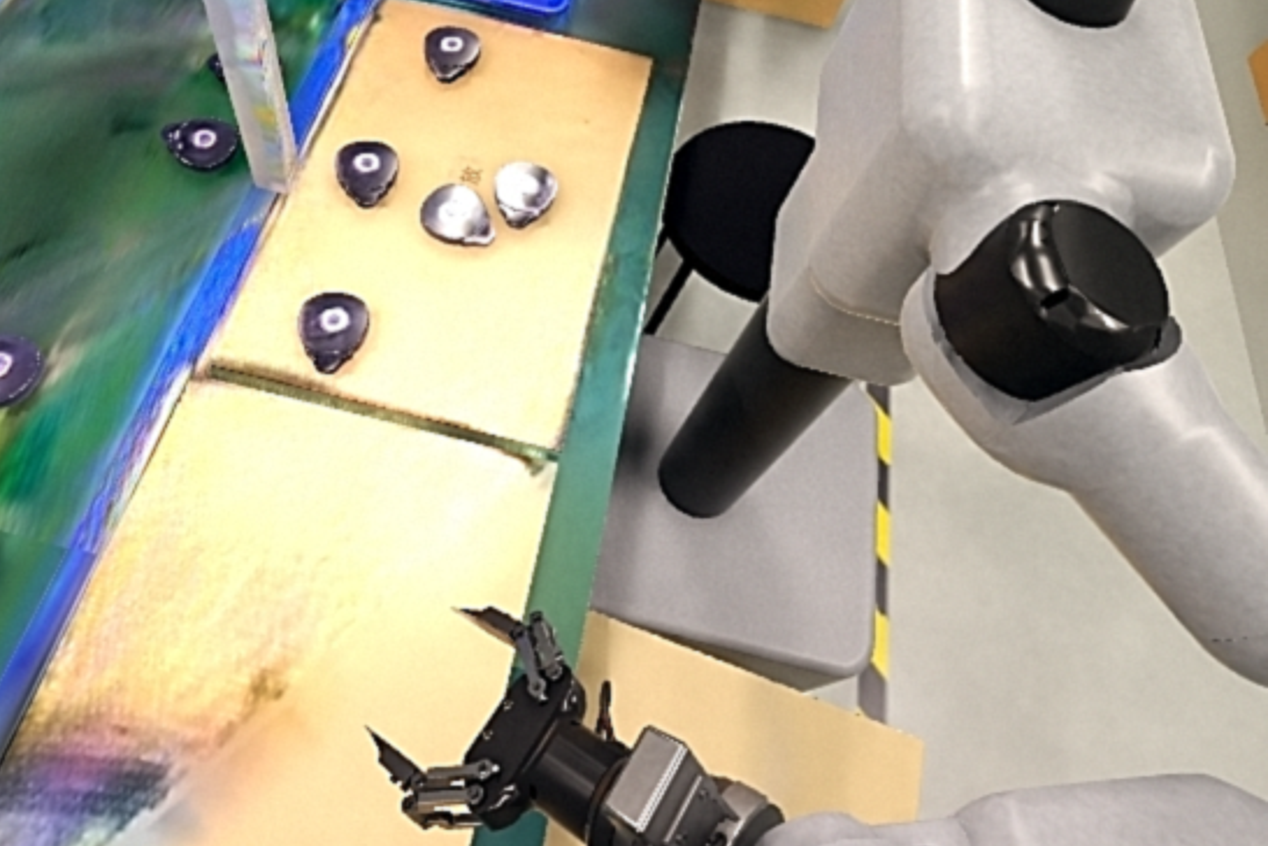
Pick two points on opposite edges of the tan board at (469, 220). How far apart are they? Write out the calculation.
Actual size: about 35.3 cm
Edges: (297, 178), (607, 255)
Size in the image = sqrt((607 - 297)^2 + (255 - 178)^2) = 319 px
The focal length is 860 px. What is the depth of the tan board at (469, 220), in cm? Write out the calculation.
Distance from the camera = focal length * actual size / size in the image = 860 * 35.3 / 319 = 95.2 cm
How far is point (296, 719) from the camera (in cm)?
68.6
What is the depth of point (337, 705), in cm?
69.4
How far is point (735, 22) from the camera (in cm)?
227.7
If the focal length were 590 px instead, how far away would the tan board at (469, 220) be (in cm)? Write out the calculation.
Distance from the camera = focal length * actual size / size in the image = 590 * 35.3 / 319 = 65.3 cm
